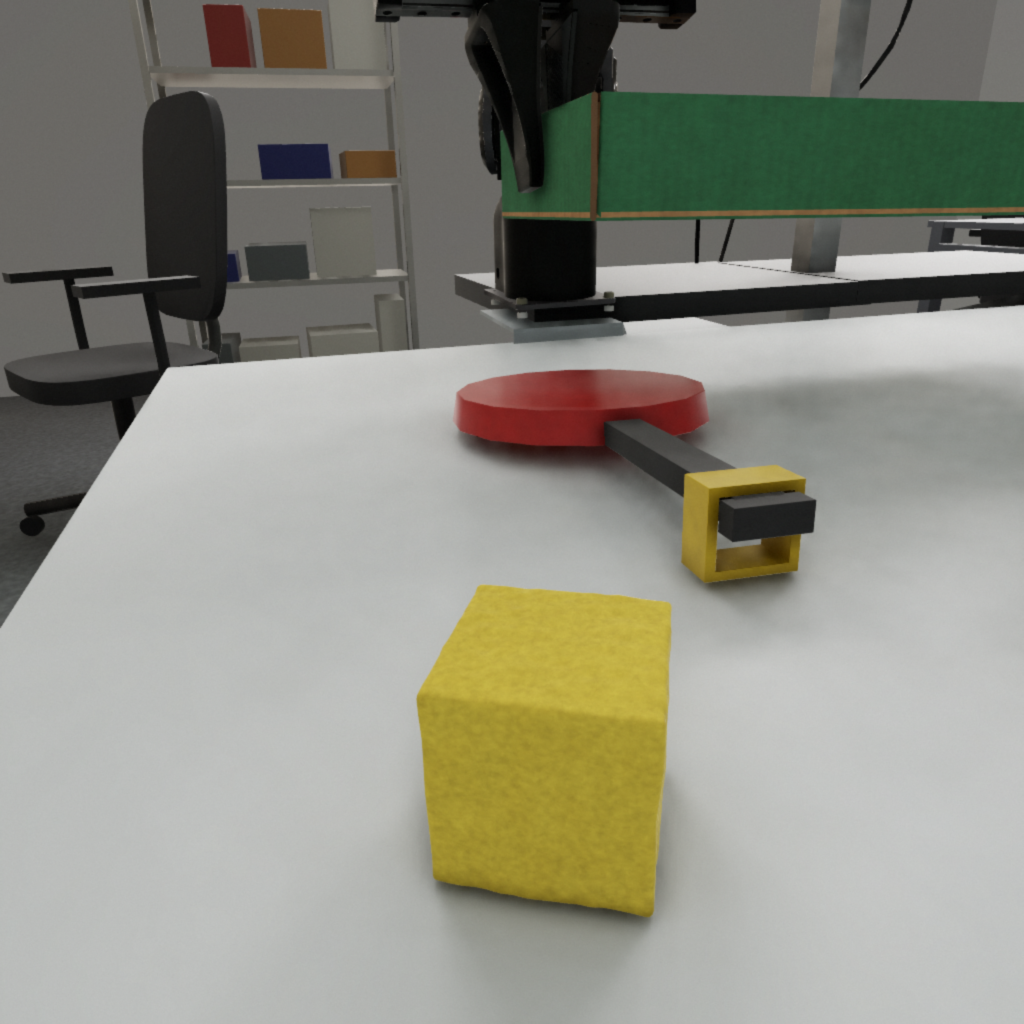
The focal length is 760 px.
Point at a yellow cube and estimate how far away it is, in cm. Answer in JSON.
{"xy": [507, 804], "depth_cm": 10.9}
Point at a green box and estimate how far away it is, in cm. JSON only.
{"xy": [946, 161], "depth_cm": 32.3}
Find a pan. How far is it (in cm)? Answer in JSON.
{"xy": [635, 425], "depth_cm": 28.4}
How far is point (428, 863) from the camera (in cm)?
12.2
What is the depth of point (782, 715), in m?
0.154
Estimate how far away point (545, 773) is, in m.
0.106
